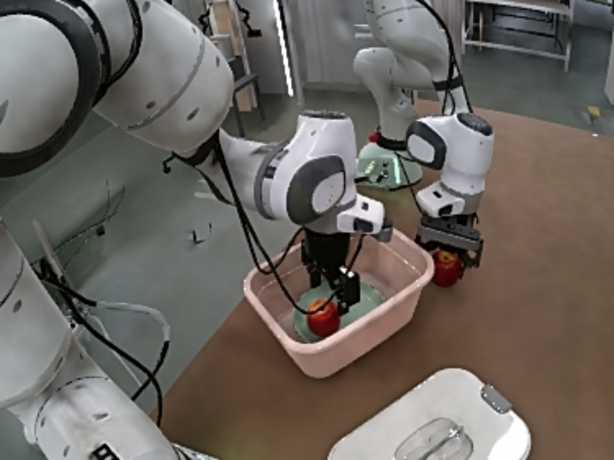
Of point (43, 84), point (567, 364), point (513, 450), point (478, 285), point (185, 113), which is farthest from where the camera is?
point (478, 285)

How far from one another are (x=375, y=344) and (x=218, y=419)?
0.334m

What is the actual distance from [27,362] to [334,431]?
1.802 ft

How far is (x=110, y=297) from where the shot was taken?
1991 mm

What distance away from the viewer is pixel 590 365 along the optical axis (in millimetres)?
654

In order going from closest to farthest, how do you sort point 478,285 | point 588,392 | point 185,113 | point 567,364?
point 185,113 < point 588,392 < point 567,364 < point 478,285

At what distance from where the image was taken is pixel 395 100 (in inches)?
41.91

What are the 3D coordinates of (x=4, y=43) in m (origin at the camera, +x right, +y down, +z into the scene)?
(-0.131, -0.086, 0.131)

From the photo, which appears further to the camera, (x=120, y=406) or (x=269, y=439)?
(x=269, y=439)

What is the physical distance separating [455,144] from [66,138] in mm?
639

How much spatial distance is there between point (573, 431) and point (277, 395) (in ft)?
1.860

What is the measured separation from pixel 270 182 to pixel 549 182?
105.2 centimetres

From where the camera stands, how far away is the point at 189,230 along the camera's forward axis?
2370 millimetres

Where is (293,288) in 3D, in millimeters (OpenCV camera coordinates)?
(-27, 124, 847)

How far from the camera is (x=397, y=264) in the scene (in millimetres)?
833

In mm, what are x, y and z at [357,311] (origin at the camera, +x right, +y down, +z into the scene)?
(107, 170, 834)

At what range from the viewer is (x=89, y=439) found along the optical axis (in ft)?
0.884

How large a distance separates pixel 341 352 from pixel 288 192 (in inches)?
13.53

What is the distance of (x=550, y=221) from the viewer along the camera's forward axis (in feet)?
3.280

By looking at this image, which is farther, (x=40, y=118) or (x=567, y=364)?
(x=567, y=364)

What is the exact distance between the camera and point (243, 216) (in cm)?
50.8

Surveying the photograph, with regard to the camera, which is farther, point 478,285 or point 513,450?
point 478,285

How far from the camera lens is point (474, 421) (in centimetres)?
59.8
